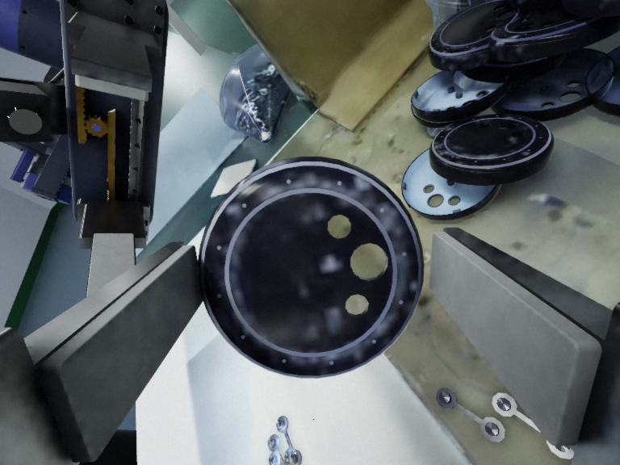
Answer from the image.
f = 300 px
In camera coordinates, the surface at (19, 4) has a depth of 0.261 metres.
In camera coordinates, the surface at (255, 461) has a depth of 0.211 metres.
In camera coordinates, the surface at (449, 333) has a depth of 0.174 metres.
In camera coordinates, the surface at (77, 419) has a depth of 0.042 metres.
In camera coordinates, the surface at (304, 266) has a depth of 0.083 metres.
